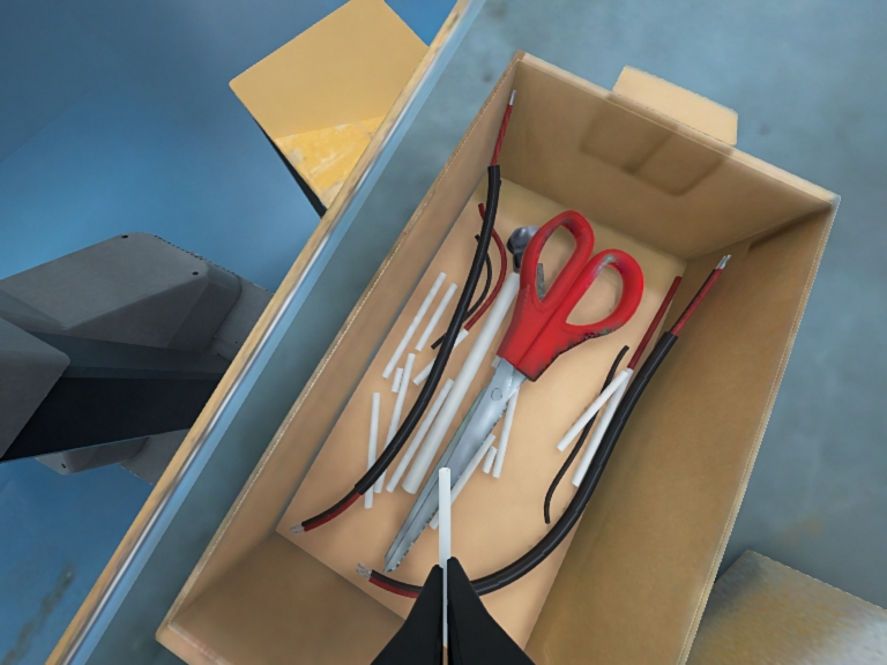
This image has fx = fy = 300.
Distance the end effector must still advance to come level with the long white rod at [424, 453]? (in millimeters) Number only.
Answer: 40
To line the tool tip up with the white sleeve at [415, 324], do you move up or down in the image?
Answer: up
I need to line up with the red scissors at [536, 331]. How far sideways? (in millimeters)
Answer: right by 42
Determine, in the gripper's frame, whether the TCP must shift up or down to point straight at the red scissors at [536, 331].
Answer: up
